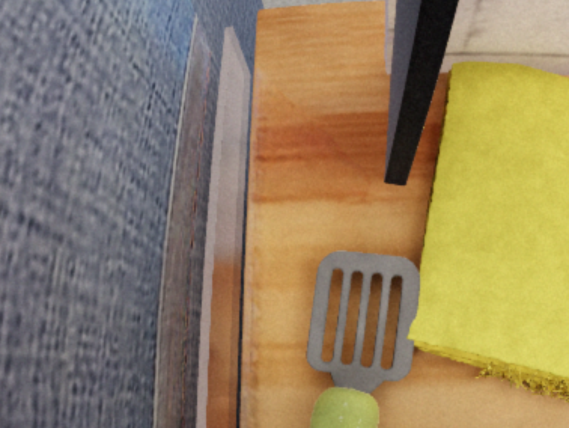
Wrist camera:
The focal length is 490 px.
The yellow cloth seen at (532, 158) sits 14.8 cm from the camera.
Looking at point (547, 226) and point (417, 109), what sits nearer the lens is point (417, 109).
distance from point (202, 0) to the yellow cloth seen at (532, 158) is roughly 16.1 cm
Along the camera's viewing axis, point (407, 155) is 14.0 cm out.
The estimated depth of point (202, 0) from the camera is 21.5 cm.
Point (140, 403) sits 13.4 cm from the camera.
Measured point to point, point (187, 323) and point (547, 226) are 13.3 cm apart.
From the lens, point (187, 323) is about 18.0 cm away.
